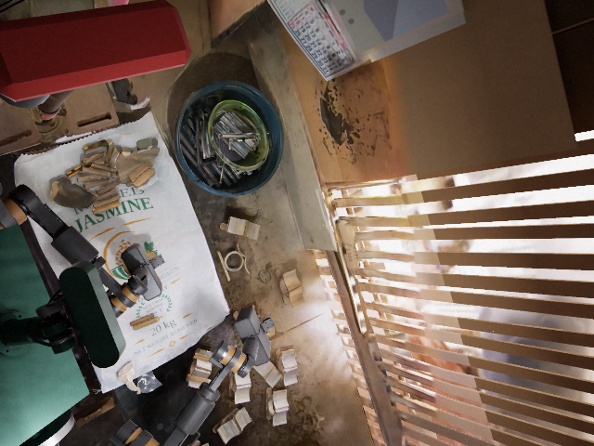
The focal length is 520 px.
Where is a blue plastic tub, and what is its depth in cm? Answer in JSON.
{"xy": [275, 152], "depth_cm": 173.1}
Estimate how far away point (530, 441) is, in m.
1.424
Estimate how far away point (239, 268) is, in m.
1.692
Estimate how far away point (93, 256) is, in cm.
117.3
